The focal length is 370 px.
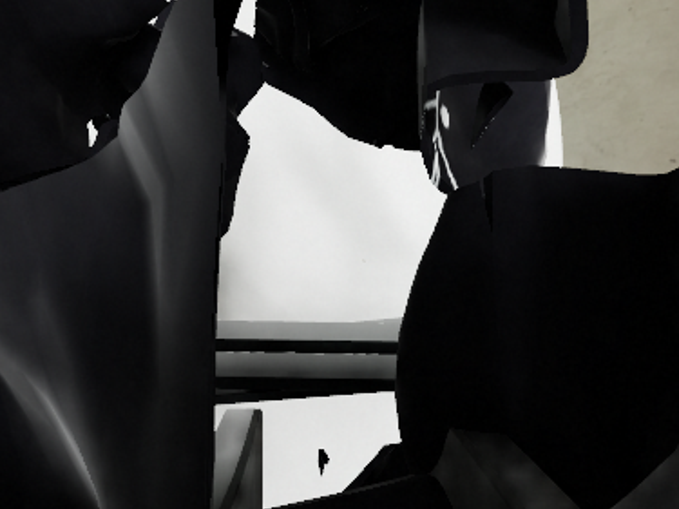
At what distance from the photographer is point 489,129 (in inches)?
4.11

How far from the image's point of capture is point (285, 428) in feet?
1.217

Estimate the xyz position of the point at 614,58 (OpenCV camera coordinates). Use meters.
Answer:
(0.749, -0.540, 1.073)

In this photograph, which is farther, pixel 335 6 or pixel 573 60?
pixel 335 6

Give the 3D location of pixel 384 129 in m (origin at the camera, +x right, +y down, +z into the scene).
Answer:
(0.019, -0.055, 0.163)

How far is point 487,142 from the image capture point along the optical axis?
0.102m

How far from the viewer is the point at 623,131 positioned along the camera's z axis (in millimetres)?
1087

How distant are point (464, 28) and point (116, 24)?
0.102 meters

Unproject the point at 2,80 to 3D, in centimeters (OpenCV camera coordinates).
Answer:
(-8.4, -4.3, 8.4)

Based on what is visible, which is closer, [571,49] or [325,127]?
[571,49]

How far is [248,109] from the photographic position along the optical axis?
34.8 cm

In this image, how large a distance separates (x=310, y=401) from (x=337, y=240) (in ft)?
0.534

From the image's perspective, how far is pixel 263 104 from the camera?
34.9cm

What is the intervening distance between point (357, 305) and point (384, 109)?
0.763ft

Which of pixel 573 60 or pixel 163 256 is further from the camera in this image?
pixel 573 60

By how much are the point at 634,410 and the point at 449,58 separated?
6.0cm

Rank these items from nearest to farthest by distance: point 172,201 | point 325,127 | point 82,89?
point 172,201
point 82,89
point 325,127

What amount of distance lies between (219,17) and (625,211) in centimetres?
6.0

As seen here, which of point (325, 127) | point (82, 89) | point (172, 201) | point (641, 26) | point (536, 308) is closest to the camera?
point (172, 201)

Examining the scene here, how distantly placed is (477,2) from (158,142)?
0.073 m

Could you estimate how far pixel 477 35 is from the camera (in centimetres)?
6.9

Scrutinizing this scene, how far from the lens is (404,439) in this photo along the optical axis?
0.066 metres

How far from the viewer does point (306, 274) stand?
36.2cm
